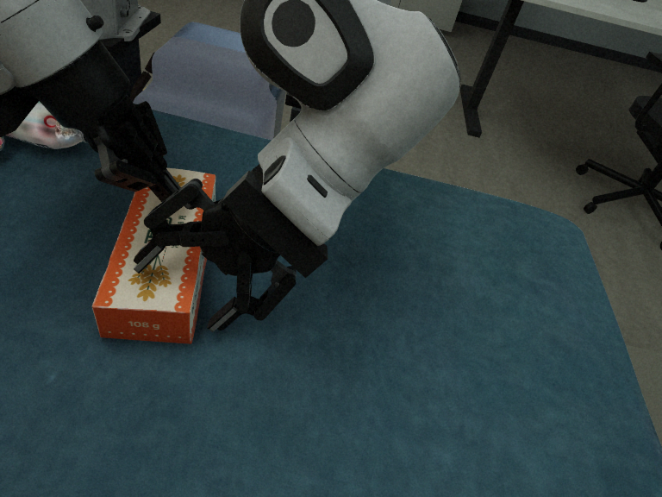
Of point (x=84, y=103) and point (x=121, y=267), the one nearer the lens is point (x=84, y=103).
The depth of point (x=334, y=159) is thirty-nine centimetres.
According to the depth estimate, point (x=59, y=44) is thirty-eight centimetres from the camera.
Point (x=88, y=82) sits forty-one centimetres from the camera.
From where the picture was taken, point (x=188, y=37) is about ninety-seven centimetres away.
